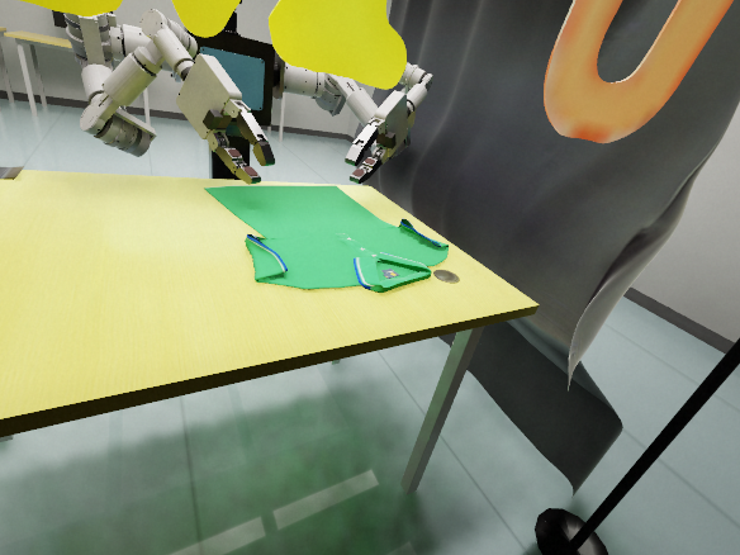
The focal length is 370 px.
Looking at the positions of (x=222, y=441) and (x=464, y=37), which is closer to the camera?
(x=222, y=441)

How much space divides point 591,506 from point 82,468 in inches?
61.16

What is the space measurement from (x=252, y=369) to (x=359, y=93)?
51.16 inches

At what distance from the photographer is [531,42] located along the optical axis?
3.498 ft

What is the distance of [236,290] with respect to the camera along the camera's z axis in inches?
24.39

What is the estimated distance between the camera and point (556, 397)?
1.277m

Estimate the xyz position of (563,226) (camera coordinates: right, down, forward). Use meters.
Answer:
(0.507, -0.134, 0.941)

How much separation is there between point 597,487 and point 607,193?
1.051m

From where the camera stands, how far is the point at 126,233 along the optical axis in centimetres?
71.4

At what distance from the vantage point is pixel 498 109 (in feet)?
3.882

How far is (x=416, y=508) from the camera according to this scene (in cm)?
110.5

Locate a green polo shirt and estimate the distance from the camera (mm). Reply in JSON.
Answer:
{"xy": [300, 257], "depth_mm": 752}

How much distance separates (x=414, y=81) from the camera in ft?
3.891

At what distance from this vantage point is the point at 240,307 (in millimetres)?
583

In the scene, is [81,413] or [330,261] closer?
[81,413]

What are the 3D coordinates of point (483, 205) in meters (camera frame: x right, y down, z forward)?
(0.369, -0.232, 1.172)

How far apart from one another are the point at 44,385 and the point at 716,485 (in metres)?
2.051

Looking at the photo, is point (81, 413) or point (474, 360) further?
point (474, 360)
